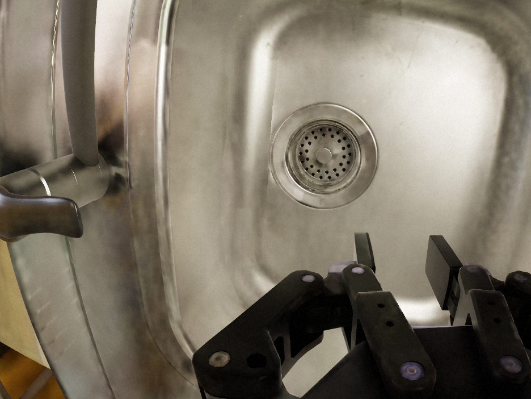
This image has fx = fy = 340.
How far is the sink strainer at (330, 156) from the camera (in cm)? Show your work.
True span ≈ 8.0 cm
Opposite edges: (288, 156), (360, 156)
Span in the image = 360 − 288 = 72 px
Distance = focal length × true span ÷ span in the image = 340 × 8.0 ÷ 72 = 37.8 cm
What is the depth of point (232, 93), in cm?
32.0
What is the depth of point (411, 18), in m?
0.291
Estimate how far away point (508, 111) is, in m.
0.312
